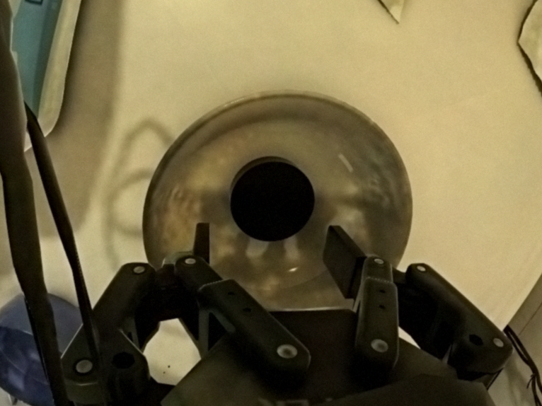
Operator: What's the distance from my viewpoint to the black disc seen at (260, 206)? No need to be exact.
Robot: about 19 cm
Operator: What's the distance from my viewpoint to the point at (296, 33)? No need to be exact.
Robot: about 17 cm
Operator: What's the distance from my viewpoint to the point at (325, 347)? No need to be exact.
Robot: about 8 cm
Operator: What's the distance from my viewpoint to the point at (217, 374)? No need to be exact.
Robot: about 7 cm
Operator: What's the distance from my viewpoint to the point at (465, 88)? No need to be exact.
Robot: about 20 cm
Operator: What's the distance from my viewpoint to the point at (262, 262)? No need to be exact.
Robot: about 21 cm
